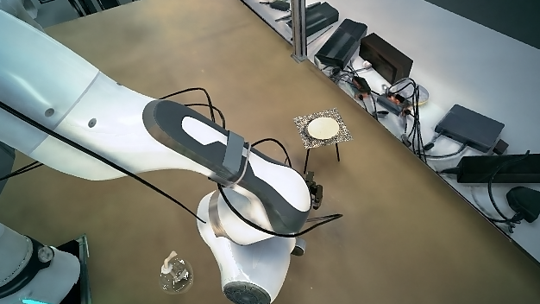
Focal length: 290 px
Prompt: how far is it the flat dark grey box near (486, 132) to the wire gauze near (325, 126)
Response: 48.6 cm.

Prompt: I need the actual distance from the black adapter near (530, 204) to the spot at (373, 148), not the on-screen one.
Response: 38.2 cm.

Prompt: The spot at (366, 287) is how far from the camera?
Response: 62.4 cm.

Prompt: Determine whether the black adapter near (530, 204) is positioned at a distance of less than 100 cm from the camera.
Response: Yes.

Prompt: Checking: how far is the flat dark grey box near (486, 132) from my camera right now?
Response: 83.4 cm.

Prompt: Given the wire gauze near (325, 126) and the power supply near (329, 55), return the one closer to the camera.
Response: The wire gauze.

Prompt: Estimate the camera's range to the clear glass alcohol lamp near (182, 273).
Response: 62.3 cm.

